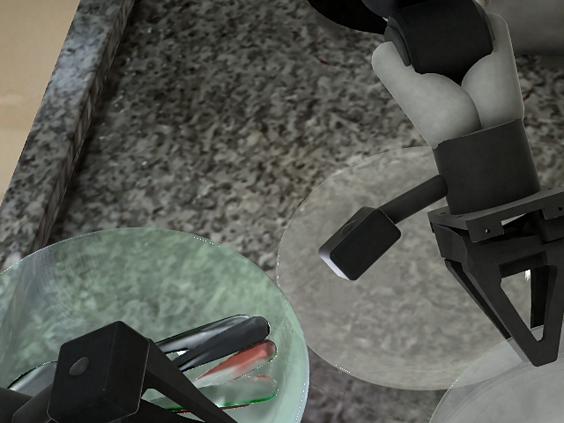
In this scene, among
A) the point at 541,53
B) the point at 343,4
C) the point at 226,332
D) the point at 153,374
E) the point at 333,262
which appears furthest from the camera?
the point at 343,4

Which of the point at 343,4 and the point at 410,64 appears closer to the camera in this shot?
the point at 410,64

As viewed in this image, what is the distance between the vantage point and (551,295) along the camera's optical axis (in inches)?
47.00

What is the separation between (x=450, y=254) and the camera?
3.984 ft

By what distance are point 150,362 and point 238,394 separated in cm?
25.5

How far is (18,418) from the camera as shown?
3.183ft

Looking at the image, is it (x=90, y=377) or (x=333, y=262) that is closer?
(x=90, y=377)

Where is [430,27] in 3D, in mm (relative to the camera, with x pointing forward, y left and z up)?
(1198, -88, 110)

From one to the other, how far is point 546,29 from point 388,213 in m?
0.317

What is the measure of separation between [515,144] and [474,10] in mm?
87

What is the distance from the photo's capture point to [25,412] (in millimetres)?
965

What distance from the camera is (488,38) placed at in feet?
3.943

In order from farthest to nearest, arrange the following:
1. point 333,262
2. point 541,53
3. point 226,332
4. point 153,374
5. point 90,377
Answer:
point 541,53 > point 226,332 > point 333,262 > point 153,374 > point 90,377

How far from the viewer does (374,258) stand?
1.174m

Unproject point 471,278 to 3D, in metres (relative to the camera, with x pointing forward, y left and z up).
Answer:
(1.184, -0.112, -0.040)

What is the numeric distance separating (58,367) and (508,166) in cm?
34.7

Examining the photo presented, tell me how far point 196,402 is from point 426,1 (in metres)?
0.321

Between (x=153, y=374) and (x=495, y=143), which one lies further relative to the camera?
(x=495, y=143)

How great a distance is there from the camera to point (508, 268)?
118.5 centimetres

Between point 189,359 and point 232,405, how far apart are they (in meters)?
0.047

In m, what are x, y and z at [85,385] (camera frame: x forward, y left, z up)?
(0.921, 0.090, -0.080)

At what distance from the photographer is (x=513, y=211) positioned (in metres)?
1.156

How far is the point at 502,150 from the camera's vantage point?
46.32 inches
